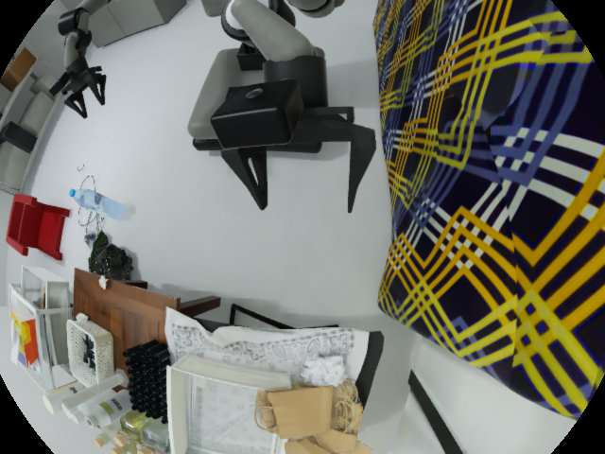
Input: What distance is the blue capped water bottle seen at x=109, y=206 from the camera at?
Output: 727 mm
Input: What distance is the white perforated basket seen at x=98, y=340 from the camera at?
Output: 356 mm
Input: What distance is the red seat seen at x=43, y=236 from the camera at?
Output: 774 mm
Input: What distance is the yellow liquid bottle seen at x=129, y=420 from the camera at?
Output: 289 mm
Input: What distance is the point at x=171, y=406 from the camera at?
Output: 294 mm
